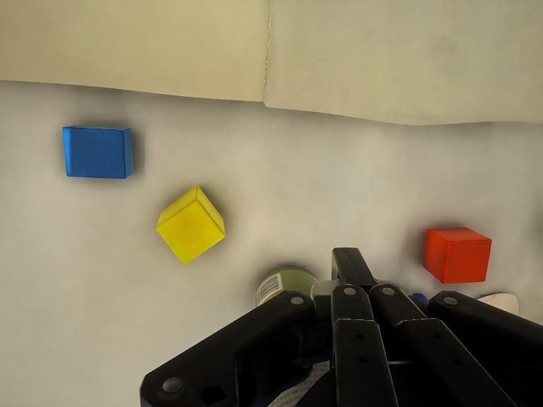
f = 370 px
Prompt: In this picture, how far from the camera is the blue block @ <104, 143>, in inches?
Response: 8.6

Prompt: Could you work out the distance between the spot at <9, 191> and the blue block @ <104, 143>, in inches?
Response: 3.1

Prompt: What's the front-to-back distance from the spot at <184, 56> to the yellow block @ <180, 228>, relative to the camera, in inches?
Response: 1.4

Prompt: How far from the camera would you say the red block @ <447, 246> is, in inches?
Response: 9.3

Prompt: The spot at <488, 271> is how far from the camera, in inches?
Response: 10.9

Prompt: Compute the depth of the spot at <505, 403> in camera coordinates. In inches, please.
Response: 2.9

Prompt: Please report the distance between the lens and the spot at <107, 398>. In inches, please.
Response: 11.3

